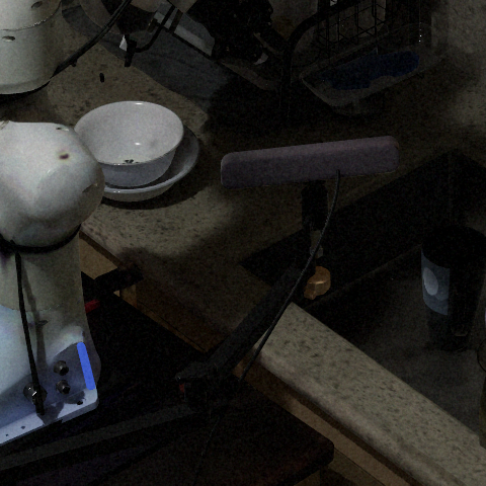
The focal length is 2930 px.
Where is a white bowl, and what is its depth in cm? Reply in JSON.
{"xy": [154, 132], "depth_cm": 393.5}
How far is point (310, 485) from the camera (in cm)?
371.5
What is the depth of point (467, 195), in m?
3.997
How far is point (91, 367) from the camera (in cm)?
349.0
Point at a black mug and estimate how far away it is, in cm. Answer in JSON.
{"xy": [455, 275], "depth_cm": 374.0}
